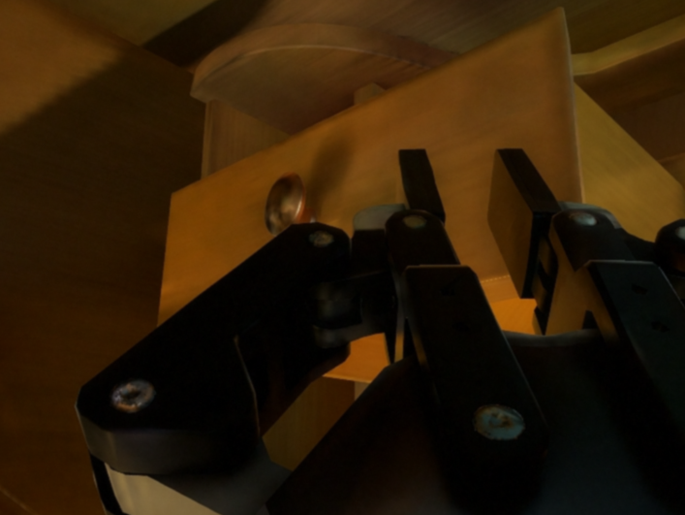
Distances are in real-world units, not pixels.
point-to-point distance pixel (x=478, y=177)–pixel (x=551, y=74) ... 3.7 centimetres
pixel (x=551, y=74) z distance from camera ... 19.7 centimetres
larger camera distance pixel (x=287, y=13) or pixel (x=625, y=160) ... pixel (x=287, y=13)
